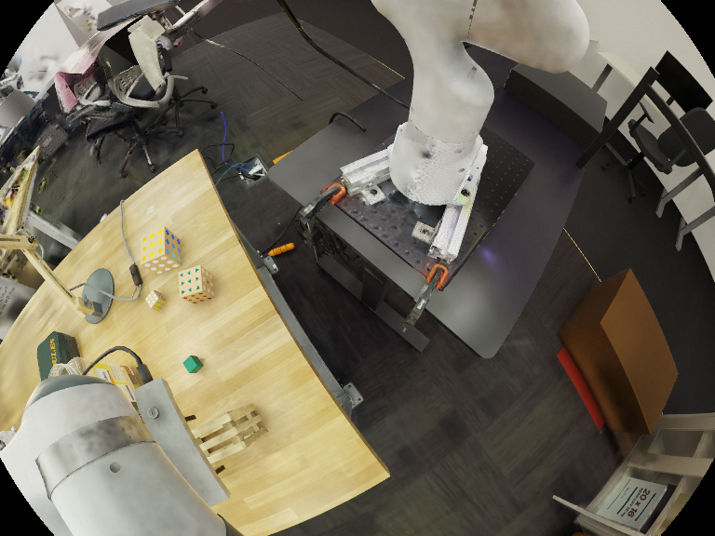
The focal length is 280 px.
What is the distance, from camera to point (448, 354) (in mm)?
1159

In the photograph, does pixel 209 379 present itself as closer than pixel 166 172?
Yes

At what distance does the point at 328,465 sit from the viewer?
403 mm

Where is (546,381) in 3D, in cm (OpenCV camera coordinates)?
(95.2, 57.3, 109.5)

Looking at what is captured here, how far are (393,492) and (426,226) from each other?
1149 millimetres

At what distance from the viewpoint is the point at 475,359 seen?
3.765 ft

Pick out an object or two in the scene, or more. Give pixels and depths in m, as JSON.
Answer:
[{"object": "light wood cube", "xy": [160, 256], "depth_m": 0.462}, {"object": "brown box", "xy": [620, 381], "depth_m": 0.824}, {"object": "desk lamp", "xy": [97, 302], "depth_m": 0.468}]

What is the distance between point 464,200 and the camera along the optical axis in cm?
46.5

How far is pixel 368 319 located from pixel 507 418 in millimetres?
831

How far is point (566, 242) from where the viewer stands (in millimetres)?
1361

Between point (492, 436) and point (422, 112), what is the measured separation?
1321mm

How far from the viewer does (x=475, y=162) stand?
1.640 feet

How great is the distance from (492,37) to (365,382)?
118.0cm

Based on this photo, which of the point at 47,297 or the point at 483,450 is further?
the point at 483,450

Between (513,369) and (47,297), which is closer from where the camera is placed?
(47,297)

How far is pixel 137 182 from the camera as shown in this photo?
150.4 centimetres

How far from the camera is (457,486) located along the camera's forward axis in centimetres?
93.9

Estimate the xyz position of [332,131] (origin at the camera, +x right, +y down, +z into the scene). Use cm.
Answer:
(-5.9, -32.7, 61.2)
